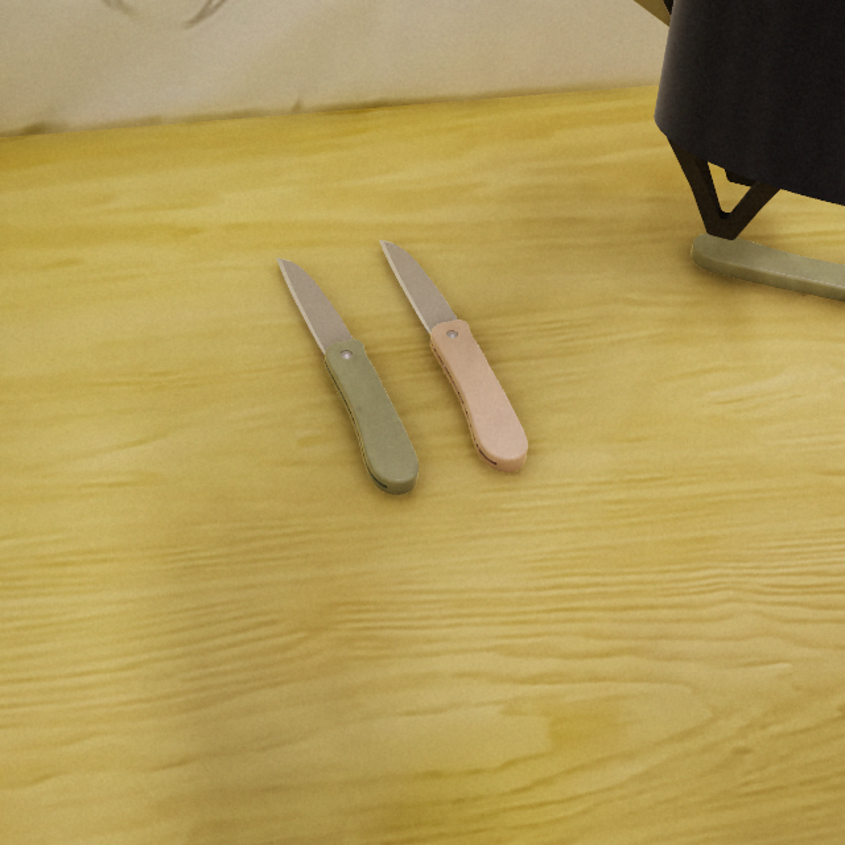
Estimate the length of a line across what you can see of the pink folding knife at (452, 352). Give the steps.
Physical size ~ 2.1 cm
Opposite edges: (437, 360), (476, 342)
Apparent size = sqrt((476 - 437)**2 + (360 - 342)**2) = 43 px
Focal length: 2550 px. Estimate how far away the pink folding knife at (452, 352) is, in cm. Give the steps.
Distance = focal length * physical size / apparent size = 2550 * 2.1 / 43 = 124.5 cm
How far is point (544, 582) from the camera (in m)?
1.15
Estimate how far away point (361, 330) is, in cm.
126.7
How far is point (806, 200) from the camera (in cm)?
137.3
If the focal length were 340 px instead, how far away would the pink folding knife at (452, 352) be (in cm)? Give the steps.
Distance = focal length * physical size / apparent size = 340 * 2.1 / 43 = 16.6 cm
